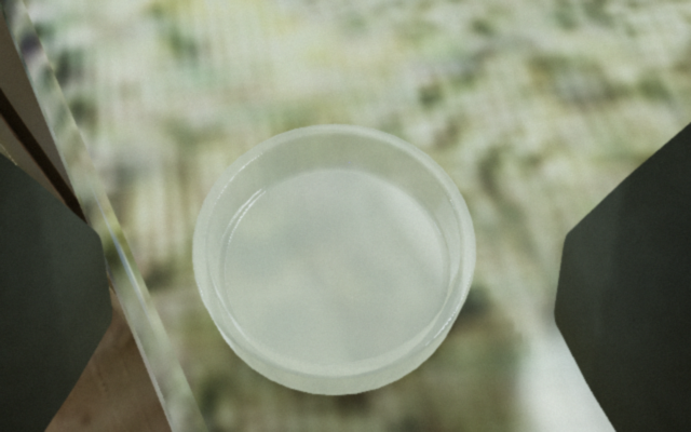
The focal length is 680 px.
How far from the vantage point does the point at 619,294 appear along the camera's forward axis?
6.4 centimetres

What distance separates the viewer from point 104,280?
3.18 inches

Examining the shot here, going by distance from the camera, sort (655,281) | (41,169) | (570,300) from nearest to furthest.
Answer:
1. (655,281)
2. (570,300)
3. (41,169)

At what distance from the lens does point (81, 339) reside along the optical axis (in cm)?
7.4

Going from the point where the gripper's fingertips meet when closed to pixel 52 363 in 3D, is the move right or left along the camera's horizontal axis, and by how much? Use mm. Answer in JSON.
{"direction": "left", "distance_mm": 27}

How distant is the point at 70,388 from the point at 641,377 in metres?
0.06

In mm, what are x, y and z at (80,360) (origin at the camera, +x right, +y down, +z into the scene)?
(-29, 16, 74)

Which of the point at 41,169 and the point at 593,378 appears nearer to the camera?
the point at 593,378

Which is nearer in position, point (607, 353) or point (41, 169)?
point (607, 353)

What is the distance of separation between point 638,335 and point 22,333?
0.06 meters

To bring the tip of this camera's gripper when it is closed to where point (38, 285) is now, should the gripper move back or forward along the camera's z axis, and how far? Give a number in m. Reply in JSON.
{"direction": "back", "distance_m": 0.018}

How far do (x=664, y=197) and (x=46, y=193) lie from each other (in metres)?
0.06

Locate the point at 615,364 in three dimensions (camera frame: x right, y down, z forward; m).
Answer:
(0.026, 0.014, 0.065)

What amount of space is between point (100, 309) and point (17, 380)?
0.02m

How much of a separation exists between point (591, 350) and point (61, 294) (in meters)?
0.06

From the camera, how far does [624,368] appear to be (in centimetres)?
6.4

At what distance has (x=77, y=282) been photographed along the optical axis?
7.3 centimetres

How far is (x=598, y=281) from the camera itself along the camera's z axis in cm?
6.9

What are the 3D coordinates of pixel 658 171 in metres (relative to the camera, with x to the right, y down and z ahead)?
(0.026, -0.004, 0.057)

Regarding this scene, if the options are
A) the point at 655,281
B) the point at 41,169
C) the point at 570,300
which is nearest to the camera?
the point at 655,281

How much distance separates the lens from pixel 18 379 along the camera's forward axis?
2.39 inches

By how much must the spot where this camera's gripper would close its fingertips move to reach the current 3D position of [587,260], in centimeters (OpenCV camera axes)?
(2.7, -0.2, -1.0)

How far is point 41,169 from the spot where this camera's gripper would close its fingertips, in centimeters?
27.6

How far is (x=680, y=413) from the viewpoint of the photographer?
0.05 m

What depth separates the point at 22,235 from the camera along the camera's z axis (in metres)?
0.06
